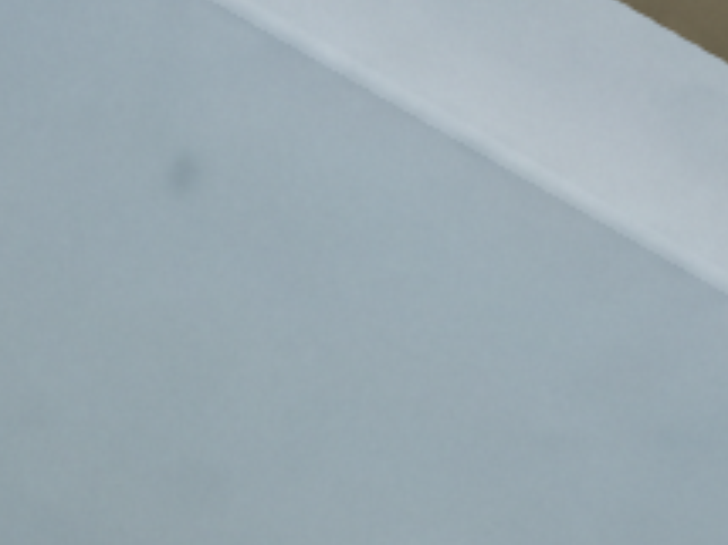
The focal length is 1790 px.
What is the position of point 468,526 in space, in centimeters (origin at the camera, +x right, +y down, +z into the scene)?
(1.3, 3.1, 21.4)

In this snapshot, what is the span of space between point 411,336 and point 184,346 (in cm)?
3.1

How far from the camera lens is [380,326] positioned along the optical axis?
20.0 centimetres

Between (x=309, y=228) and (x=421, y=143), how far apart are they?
1.9cm

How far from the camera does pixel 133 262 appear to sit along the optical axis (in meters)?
0.209

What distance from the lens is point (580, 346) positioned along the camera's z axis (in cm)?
19.0

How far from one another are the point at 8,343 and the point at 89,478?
0.89 inches

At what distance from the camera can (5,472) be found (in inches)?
9.59

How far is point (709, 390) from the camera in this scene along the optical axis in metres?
0.186

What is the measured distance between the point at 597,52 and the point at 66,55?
58 millimetres

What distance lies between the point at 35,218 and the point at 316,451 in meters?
0.043

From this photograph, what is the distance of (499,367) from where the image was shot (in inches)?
7.72

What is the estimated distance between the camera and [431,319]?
0.196m

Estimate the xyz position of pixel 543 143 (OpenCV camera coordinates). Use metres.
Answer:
(0.018, -0.013, 0.182)

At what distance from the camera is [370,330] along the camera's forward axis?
0.201 m

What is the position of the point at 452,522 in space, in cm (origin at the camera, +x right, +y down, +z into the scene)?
(1.1, 3.0, 21.4)

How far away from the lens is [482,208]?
18.4 cm
